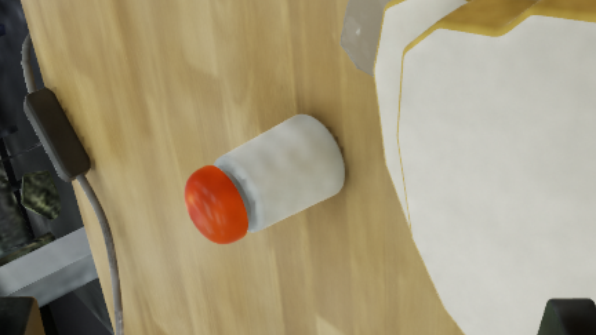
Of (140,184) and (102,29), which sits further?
(140,184)

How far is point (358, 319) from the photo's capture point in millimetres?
338

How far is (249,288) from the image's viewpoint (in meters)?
0.41

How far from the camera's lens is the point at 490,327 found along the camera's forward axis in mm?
206

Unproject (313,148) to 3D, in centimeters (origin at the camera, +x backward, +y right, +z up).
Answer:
(-29.1, 0.6, 0.7)

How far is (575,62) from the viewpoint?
154 millimetres

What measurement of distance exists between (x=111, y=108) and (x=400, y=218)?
23.9 centimetres

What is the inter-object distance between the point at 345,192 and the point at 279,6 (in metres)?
0.07

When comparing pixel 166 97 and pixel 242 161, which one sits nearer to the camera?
pixel 242 161

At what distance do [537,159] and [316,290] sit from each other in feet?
0.65

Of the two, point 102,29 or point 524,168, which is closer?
point 524,168

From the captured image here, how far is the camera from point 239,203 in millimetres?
274

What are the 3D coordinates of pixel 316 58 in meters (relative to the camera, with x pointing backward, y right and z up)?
(-0.286, 0.007, 0.039)

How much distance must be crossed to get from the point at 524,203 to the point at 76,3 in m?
0.33

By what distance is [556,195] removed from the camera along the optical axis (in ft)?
0.56

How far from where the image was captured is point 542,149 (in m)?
0.17

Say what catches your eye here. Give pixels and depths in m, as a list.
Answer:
- small white bottle (266, 174): 0.281 m
- lamp cable (95, 206): 0.532 m
- inline switch (47, 110): 0.527 m

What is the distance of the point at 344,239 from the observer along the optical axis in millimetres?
321
